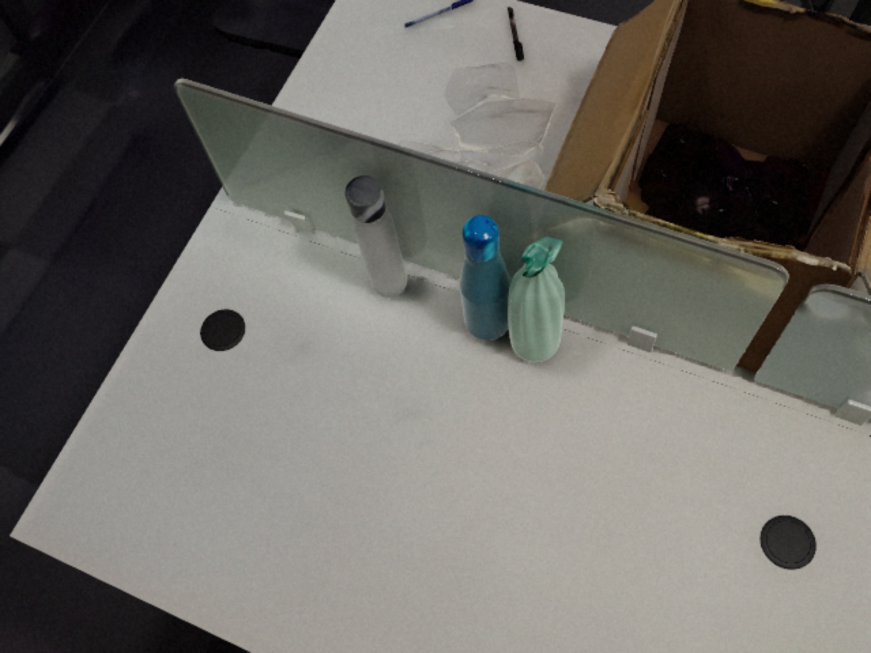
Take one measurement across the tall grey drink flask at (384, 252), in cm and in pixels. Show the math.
Physical size: about 5.6 cm
Edges: (363, 260), (399, 248)
Size in the image = sqrt((399 - 363)^2 + (260 - 248)^2) = 38 px
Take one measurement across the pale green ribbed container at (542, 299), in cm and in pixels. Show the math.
Physical size: about 7.9 cm
Edges: (508, 299), (564, 299)
Size in the image = 564 - 508 = 56 px
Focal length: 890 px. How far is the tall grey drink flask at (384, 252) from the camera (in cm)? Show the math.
Distance from the camera = focal length * physical size / size in the image = 890 * 5.6 / 38 = 131.2 cm
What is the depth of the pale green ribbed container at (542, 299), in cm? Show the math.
Distance from the camera = focal length * physical size / size in the image = 890 * 7.9 / 56 = 125.6 cm
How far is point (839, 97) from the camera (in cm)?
129.1
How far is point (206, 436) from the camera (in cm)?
134.8
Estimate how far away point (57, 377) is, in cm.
224.7
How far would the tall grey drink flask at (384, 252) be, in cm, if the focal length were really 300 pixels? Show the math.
Distance from the camera = focal length * physical size / size in the image = 300 * 5.6 / 38 = 44.2 cm
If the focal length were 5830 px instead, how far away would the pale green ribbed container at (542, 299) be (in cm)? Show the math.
Distance from the camera = focal length * physical size / size in the image = 5830 * 7.9 / 56 = 822.4 cm
